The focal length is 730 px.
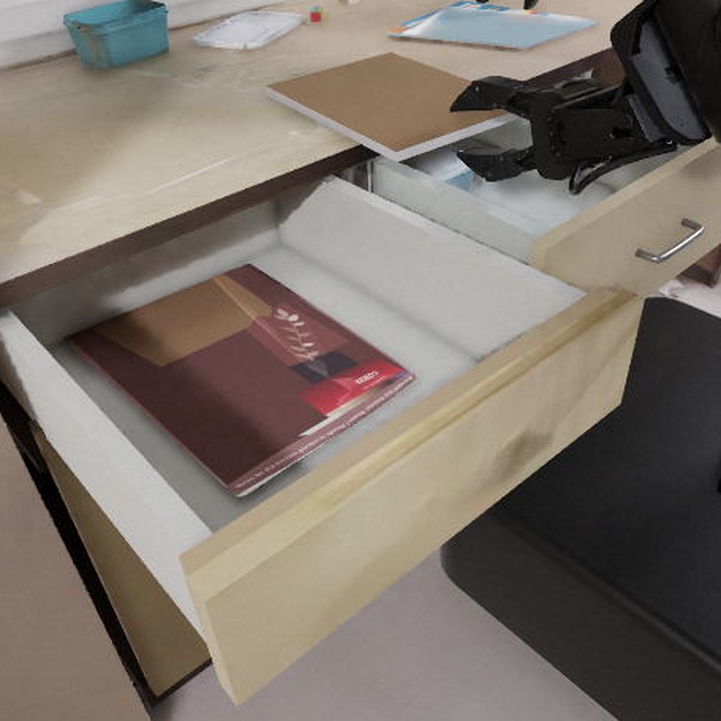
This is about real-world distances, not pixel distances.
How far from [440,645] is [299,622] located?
70.5 centimetres

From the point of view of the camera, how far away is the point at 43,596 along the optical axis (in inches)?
30.77

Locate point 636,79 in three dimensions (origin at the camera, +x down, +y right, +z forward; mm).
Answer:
(-206, 203, 524)

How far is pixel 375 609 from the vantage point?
1151 mm

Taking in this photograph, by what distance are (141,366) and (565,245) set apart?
0.432 m

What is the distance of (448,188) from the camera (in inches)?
30.24

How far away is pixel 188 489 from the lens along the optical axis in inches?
24.18

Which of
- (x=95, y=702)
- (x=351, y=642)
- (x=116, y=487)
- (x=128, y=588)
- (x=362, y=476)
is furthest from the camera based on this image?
(x=351, y=642)

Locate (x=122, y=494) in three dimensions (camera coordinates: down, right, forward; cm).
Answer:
(9.2, -16.4, 50.5)

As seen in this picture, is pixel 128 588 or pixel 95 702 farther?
pixel 95 702

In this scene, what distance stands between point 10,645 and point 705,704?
29.04 inches

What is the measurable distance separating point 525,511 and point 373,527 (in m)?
0.474

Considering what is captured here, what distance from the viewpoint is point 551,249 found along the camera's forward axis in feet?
2.157

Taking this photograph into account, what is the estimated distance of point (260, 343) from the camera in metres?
0.755

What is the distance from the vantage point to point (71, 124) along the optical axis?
879mm

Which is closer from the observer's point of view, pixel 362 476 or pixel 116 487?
pixel 362 476

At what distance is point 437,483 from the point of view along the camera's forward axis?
0.498m
